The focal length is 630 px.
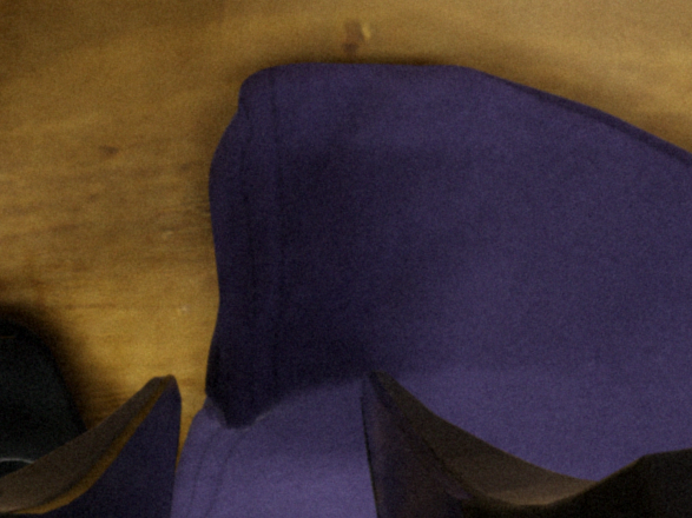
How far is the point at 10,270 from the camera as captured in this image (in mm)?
163

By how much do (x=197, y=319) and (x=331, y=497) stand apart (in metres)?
0.07

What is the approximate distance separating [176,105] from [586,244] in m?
0.10

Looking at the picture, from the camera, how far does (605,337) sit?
0.16m

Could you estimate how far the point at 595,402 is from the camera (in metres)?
0.17

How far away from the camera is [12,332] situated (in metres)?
0.16

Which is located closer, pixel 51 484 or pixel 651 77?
pixel 51 484

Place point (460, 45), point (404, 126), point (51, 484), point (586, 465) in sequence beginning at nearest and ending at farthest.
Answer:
point (51, 484) → point (404, 126) → point (460, 45) → point (586, 465)

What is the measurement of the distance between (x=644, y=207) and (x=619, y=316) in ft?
0.11

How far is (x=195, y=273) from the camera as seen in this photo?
170mm

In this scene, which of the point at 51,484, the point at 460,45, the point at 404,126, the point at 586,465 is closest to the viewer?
the point at 51,484

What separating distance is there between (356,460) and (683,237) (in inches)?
4.45

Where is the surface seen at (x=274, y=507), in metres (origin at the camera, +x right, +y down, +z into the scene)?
(-0.023, 0.082, 0.194)

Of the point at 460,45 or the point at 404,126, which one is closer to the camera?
the point at 404,126

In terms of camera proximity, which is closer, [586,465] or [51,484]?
[51,484]

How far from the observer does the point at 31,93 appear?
0.14m

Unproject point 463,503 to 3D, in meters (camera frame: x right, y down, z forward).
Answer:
(0.015, 0.029, 0.071)

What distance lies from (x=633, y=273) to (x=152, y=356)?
138mm

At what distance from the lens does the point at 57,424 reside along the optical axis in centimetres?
16.5

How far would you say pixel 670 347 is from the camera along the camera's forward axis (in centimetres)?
16.0

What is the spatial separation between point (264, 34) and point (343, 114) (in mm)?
33

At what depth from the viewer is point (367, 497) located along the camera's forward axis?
19.2 centimetres

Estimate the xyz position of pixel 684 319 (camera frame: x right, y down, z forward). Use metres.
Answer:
(0.093, 0.014, 0.154)
